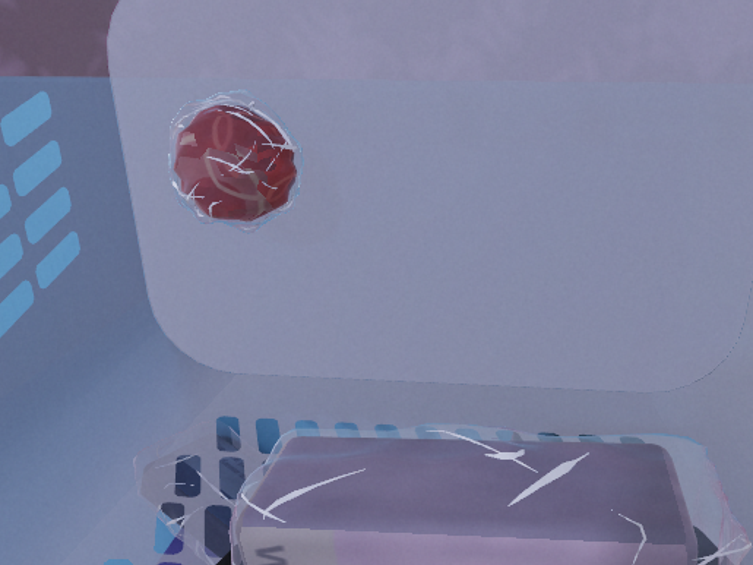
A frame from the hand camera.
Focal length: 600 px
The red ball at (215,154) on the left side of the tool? Yes
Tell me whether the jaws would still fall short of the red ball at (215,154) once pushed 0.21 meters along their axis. No
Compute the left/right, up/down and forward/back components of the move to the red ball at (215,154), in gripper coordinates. Left: 0.074 meters / up: 0.037 meters / forward: 0.105 meters
